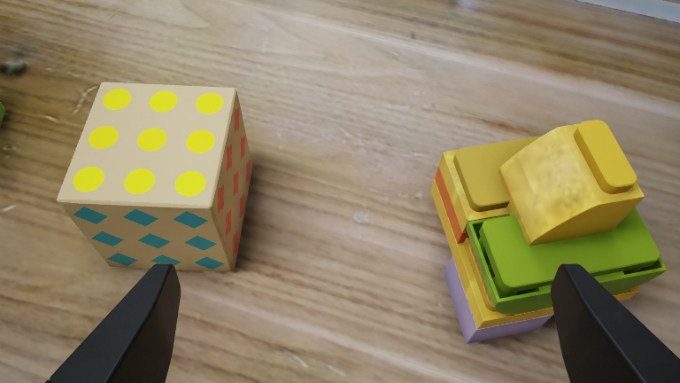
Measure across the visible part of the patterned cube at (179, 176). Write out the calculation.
True size ≈ 7.8 cm
Endpoints: (67, 172), (250, 180)
Size in the image = √((250 - 67)² + (180 - 172)²) = 183 px
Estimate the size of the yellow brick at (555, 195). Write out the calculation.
True size ≈ 4.0 cm
Endpoints: (516, 218), (625, 156)
Size in the image = √((625 - 516)² + (218 - 156)²) = 125 px
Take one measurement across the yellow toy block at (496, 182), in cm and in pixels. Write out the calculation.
True size ≈ 3.0 cm
Endpoints: (488, 143), (504, 215)
Size in the image = √((504 - 488)² + (215 - 143)²) = 74 px
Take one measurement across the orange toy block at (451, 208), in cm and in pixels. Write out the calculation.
True size ≈ 3.3 cm
Endpoints: (437, 169), (463, 242)
Size in the image = √((463 - 437)² + (242 - 169)²) = 77 px
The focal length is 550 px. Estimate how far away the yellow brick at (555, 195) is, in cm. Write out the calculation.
Depth = focal length · true size / size in the image = 550 · 4.0 / 125 = 17.6 cm
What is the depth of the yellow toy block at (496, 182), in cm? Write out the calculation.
Depth = focal length · true size / size in the image = 550 · 3.0 / 74 = 22.3 cm
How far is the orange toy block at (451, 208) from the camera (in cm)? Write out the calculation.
Depth = focal length · true size / size in the image = 550 · 3.3 / 77 = 23.6 cm
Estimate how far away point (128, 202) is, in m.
0.196
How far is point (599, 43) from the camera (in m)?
0.326
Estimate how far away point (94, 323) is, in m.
0.231
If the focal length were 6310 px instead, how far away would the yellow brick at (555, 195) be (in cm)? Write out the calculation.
Depth = focal length · true size / size in the image = 6310 · 4.0 / 125 = 201.9 cm
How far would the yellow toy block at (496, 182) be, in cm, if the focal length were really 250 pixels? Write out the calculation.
Depth = focal length · true size / size in the image = 250 · 3.0 / 74 = 10.1 cm
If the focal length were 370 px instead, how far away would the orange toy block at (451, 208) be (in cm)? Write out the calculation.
Depth = focal length · true size / size in the image = 370 · 3.3 / 77 = 15.9 cm
